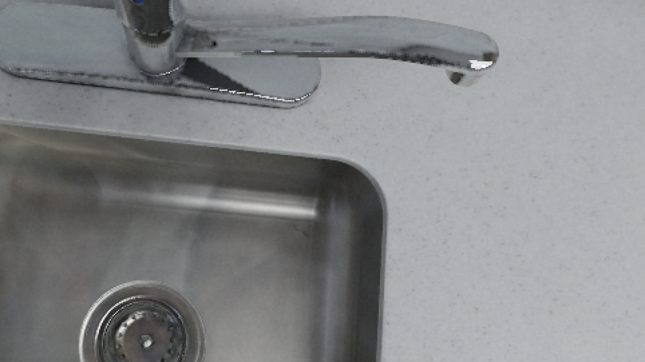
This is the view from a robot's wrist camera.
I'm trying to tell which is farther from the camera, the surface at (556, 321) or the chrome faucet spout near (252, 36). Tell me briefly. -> The surface at (556, 321) sits farther back.
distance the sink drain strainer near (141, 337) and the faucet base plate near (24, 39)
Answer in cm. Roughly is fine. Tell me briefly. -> It's about 31 centimeters.
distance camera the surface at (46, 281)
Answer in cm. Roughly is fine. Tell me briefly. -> Somewhere near 54 centimeters.
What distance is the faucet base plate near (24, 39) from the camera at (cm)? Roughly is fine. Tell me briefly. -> 42 centimeters, roughly.
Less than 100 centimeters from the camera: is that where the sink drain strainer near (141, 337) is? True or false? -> true
